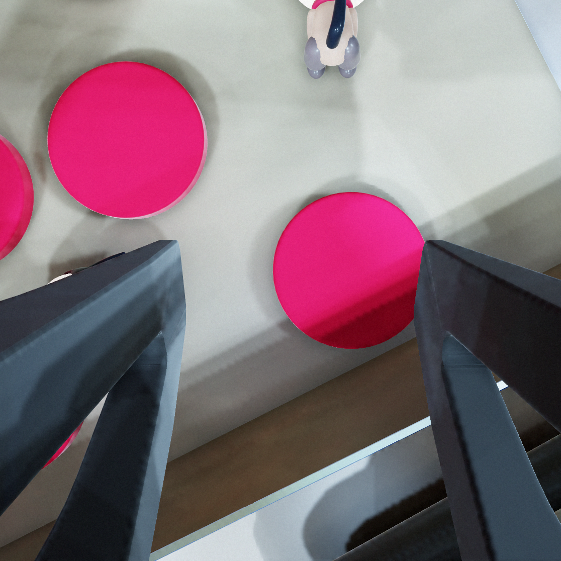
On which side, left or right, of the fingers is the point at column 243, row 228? Left.
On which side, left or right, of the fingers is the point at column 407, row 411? Right.
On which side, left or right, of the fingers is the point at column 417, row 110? Right.
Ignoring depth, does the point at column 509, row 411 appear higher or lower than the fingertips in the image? Lower.
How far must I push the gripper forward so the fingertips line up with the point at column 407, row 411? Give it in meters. About 0.019 m.
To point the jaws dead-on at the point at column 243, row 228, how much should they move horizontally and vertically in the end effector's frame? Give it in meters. Left: 0.014 m and down: 0.033 m.
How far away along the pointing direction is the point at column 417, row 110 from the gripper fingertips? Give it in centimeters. About 9.4 cm.
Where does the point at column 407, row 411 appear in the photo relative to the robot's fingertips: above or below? Below.
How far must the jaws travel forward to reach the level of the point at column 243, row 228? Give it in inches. About 3.0 in.
